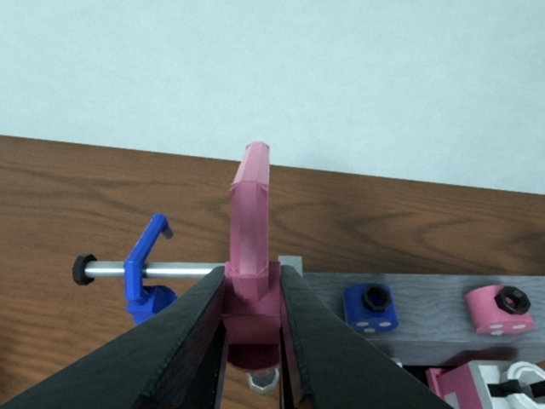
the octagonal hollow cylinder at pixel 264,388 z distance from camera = 162 millimeters
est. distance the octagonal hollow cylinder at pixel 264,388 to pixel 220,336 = 95 millimeters
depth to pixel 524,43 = 323 millimeters
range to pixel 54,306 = 368 millimeters
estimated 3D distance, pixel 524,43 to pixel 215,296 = 413 millimeters
